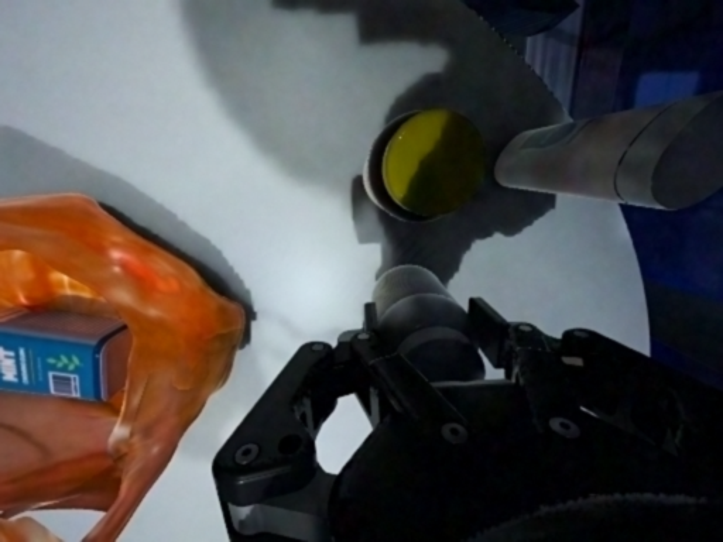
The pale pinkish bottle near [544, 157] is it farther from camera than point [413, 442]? Yes
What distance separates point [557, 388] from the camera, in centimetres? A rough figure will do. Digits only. 8
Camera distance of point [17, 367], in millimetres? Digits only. 202
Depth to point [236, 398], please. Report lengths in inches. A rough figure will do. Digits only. 11
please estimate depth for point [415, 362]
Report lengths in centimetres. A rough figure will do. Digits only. 13
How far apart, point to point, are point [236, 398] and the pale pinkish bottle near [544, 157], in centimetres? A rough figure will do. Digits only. 31
